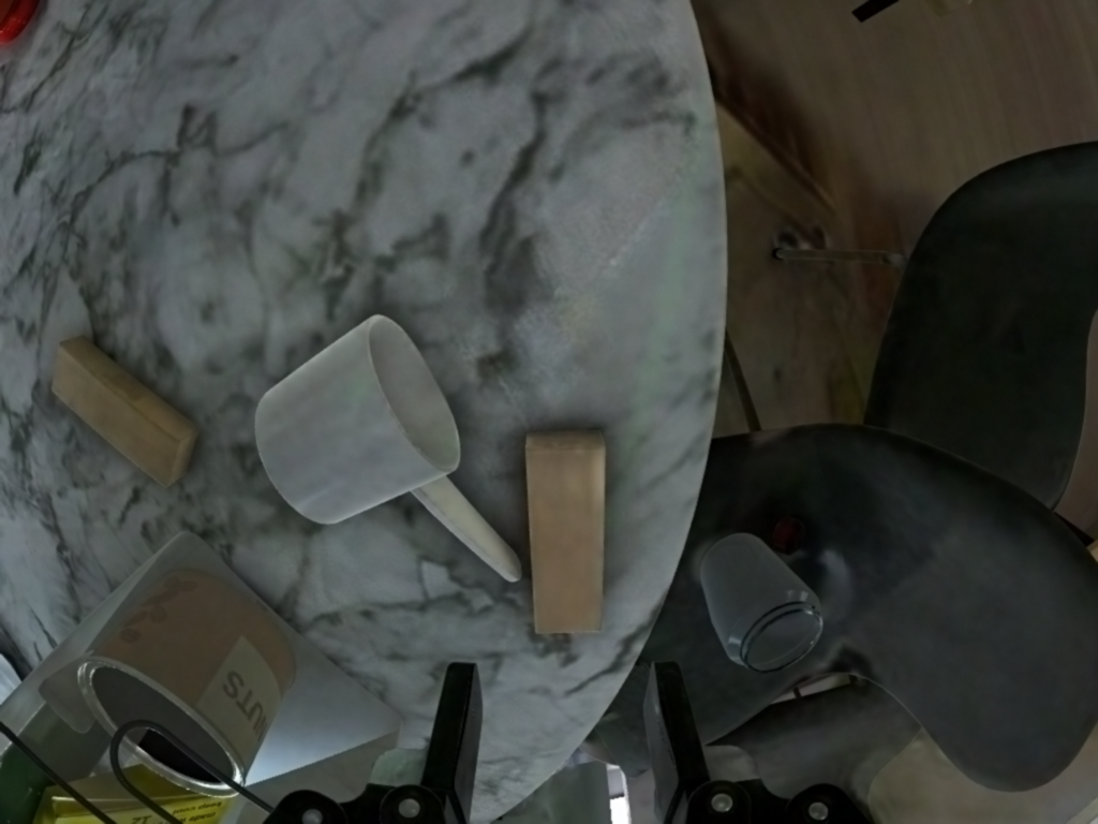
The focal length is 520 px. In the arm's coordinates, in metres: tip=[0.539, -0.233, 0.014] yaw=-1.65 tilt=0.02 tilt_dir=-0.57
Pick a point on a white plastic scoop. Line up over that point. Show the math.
White plastic scoop: pixel (361, 430)
Spot straight below the gripper: (556, 567)
Offset right in the image ≈ -0.049 m
Offset up in the image ≈ 0.061 m
Image right, in the arm's axes = (cos(yaw), sin(yaw)) = (cos(-1.65), sin(-1.65)) = (-0.079, -0.997)
Image up, in the arm's axes = (-sin(yaw), cos(yaw)) = (0.997, -0.079)
Move = offset right × image right + offset up × image up = -0.049 × (-0.079, -0.997) + 0.061 × (0.997, -0.079) = (0.065, 0.044) m
Target = tip + move = (0.539, -0.233) + (0.065, 0.044) = (0.604, -0.189) m
Length of the move = √(0.065² + 0.044²) = 0.078 m
Lined up already (within 0.02 m)? 0.078 ≥ 0.02, so no
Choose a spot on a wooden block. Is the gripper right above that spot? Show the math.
Wooden block: pixel (555, 457)
Spot straight below the gripper: (556, 567)
Offset right in the image ≈ 0.000 m
Offset up in the image ≈ 0.041 m
Image right, in the arm's axes = (cos(yaw), sin(yaw)) = (cos(-1.65), sin(-1.65)) = (-0.079, -0.997)
Image up, in the arm's axes = (-sin(yaw), cos(yaw)) = (0.997, -0.079)
Move = offset right × image right + offset up × image up = 0.000 × (-0.079, -0.997) + 0.041 × (0.997, -0.079) = (0.041, -0.003) m
Target = tip + move = (0.539, -0.233) + (0.041, -0.003) = (0.580, -0.236) m
Length of the move = √(0.041² + (-0.003)²) = 0.041 m
Lined up (within 0.02 m)? 0.041 ≥ 0.02, so no
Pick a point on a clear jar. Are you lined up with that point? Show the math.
Clear jar: pixel (751, 616)
Spot straight below the gripper: (556, 567)
Offset right in the image ≈ 0.175 m
Offset up in the image ≈ -0.191 m
Image right, in the arm's axes = (cos(yaw), sin(yaw)) = (cos(-1.65), sin(-1.65)) = (-0.079, -0.997)
Image up, in the arm's axes = (-sin(yaw), cos(yaw)) = (0.997, -0.079)
Move = offset right × image right + offset up × image up = 0.175 × (-0.079, -0.997) + (-0.191) × (0.997, -0.079) = (-0.204, -0.159) m
Target = tip + move = (0.539, -0.233) + (-0.204, -0.159) = (0.335, -0.392) m
Length of the move = √((-0.204)² + (-0.159)²) = 0.259 m
Lined up (within 0.02 m)? 0.259 ≥ 0.02, so no
